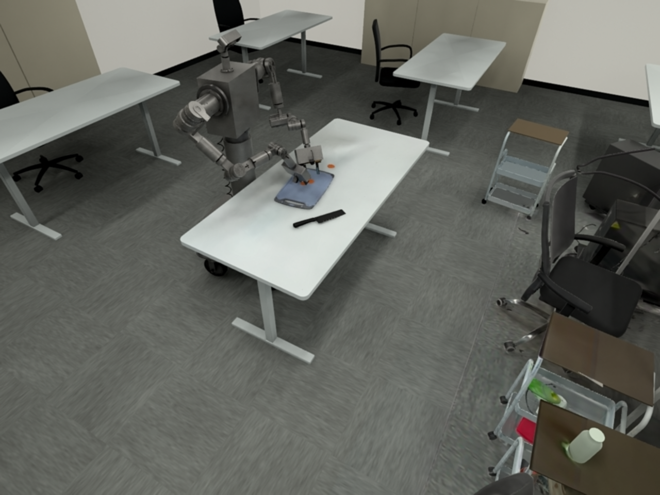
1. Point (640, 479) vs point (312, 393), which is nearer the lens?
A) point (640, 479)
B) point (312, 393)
A
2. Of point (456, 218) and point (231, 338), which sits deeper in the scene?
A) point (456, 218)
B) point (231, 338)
A
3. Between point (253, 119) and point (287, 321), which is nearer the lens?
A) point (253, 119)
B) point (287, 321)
A
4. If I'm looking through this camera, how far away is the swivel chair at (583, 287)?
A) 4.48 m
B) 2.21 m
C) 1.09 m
B
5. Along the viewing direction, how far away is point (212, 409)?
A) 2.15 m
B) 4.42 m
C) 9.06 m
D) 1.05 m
A
